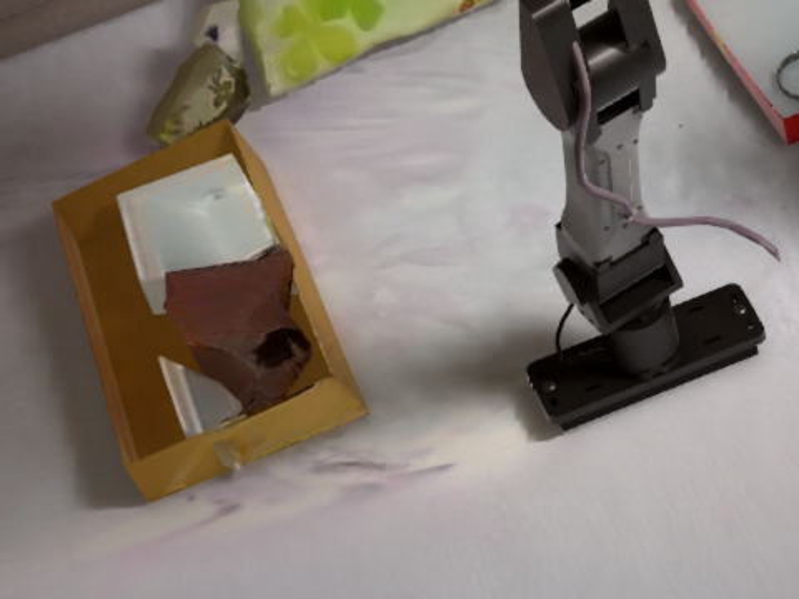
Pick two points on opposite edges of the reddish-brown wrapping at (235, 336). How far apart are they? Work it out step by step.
Real size ≈ 9.8 cm
Edges: (188, 347), (295, 324)
Apparent size = √((295 - 188)² + (347 - 324)²) = 109 px
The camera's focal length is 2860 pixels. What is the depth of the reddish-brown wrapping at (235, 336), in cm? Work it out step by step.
Depth = focal length × real size / apparent size = 2860 × 9.8 / 109 = 257.1 cm
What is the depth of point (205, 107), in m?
2.750
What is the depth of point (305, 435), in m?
2.478
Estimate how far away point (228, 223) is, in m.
2.613
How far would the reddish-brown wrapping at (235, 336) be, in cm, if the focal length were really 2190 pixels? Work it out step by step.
Depth = focal length × real size / apparent size = 2190 × 9.8 / 109 = 196.9 cm
